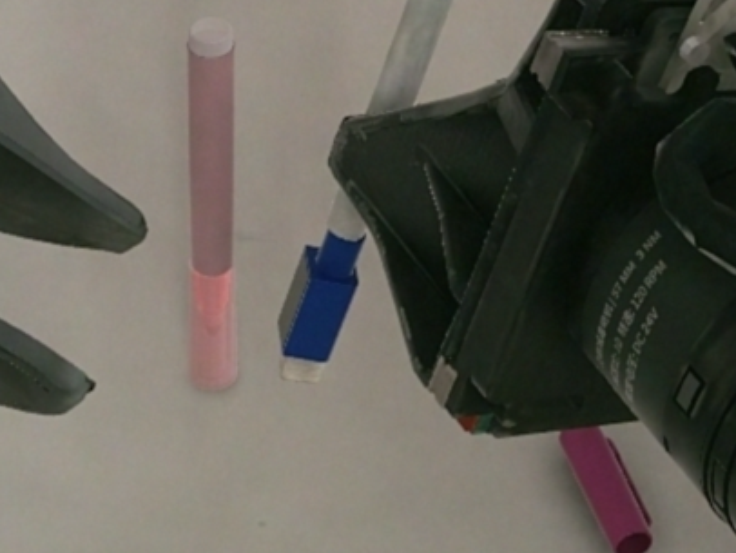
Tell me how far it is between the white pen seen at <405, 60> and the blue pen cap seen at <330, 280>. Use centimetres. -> Approx. 5.9cm
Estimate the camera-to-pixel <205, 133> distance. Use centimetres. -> Approx. 84.2cm
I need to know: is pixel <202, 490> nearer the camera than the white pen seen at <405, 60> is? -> No
